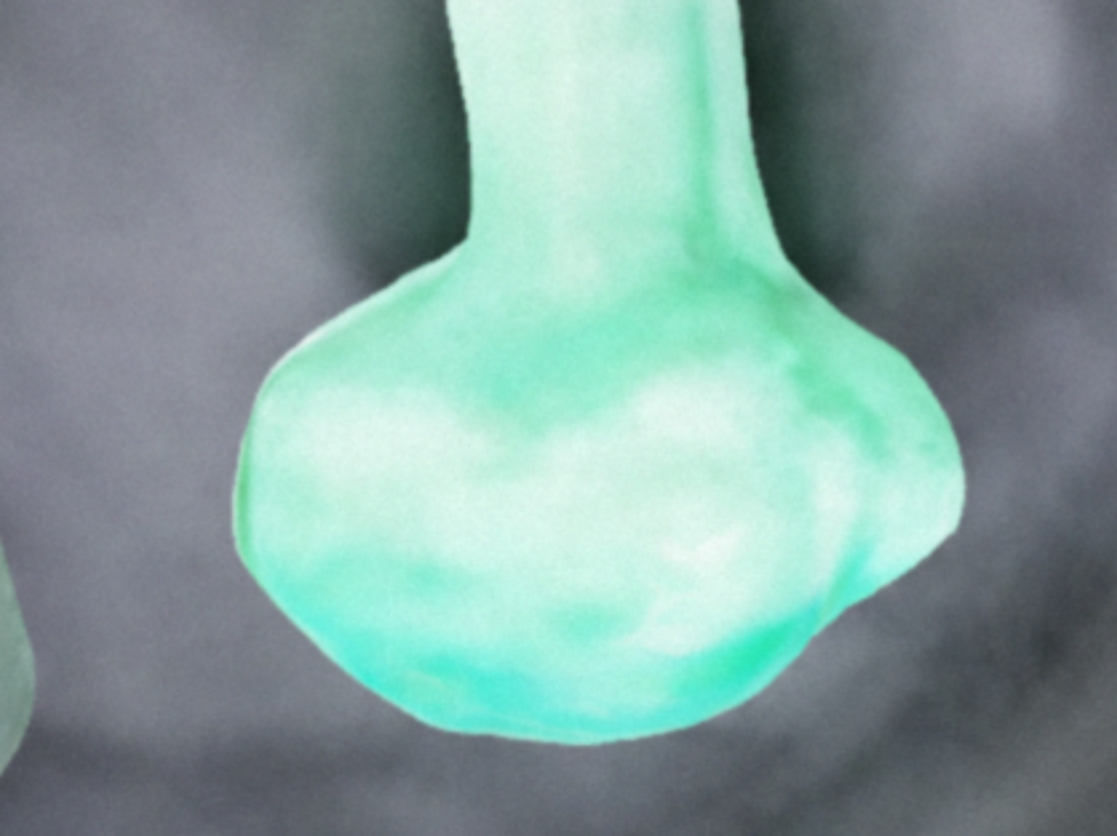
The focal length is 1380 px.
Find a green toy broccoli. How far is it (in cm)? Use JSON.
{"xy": [597, 519], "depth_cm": 8.6}
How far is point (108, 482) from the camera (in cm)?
13.6
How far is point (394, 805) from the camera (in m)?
0.159
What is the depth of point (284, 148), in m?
0.123
